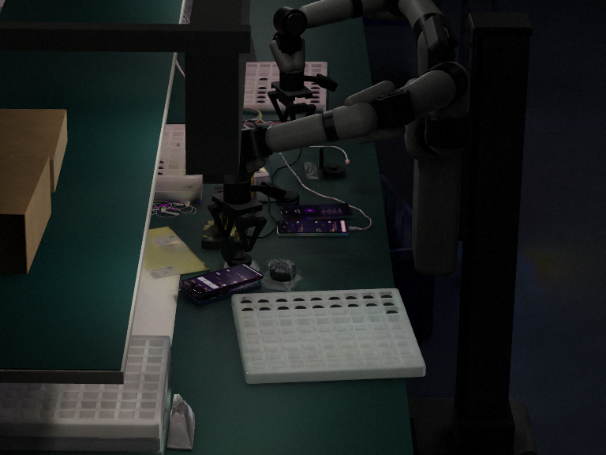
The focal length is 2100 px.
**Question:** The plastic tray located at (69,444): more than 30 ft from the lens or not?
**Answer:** No.

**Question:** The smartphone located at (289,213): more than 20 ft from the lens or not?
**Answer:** No.

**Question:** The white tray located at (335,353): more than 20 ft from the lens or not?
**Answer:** No.

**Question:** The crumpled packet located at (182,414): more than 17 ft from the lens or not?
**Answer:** No.

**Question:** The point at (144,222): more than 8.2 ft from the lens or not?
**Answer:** Yes.

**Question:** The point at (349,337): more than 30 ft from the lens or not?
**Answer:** No.

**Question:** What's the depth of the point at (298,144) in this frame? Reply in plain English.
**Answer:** 13.8 ft from the camera.

